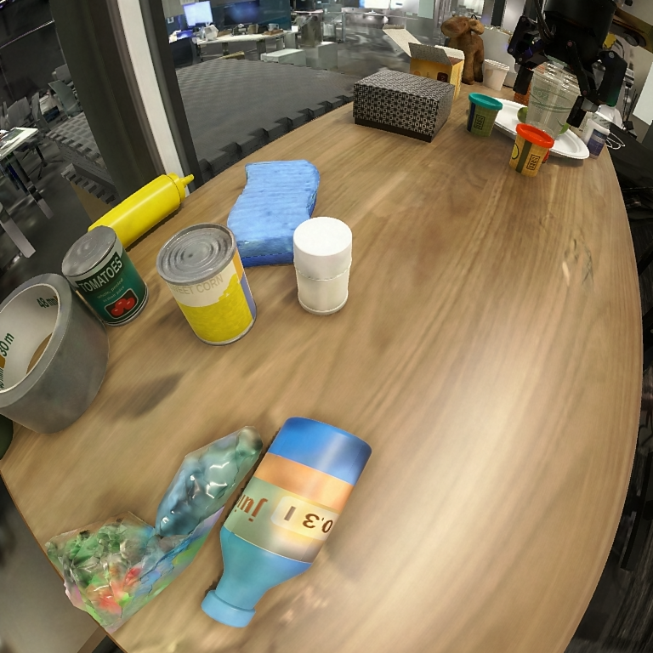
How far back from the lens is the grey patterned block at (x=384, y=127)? About 369 mm.
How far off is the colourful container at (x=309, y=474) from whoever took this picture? About 133 mm.
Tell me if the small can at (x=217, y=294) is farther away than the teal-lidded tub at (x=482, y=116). No.
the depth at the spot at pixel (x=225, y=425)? About 175 mm.
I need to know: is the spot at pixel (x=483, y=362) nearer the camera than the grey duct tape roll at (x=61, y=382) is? No.
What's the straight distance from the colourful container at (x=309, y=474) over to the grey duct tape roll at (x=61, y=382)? About 155 mm.
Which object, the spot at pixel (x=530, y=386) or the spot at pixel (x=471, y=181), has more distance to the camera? The spot at pixel (x=471, y=181).
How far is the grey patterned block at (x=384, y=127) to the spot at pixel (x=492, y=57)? About 552 mm.
